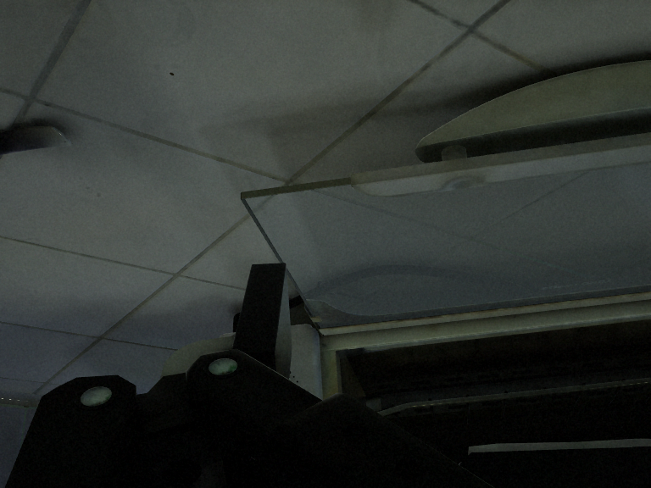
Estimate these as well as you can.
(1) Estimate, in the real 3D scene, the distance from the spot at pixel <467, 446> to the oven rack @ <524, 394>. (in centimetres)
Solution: 19.2 cm
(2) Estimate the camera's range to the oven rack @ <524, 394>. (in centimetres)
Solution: 39.8 cm
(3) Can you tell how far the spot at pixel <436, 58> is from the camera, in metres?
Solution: 0.260 m
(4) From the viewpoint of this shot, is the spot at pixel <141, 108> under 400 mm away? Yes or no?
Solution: Yes
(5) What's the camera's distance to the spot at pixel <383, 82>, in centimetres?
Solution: 27.0 cm
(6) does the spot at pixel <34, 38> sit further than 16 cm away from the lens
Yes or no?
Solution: Yes
